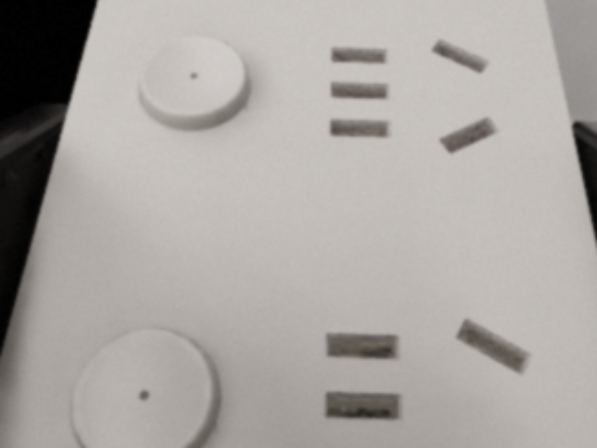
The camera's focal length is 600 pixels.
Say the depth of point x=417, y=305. About 2.6 inches from the camera.
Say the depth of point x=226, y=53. About 3.2 inches from the camera.
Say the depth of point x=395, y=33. About 3.4 inches from the camera.
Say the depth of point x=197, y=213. About 2.8 inches from the camera.
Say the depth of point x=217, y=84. About 3.1 inches from the camera.
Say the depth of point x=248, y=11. About 3.5 inches from the camera.
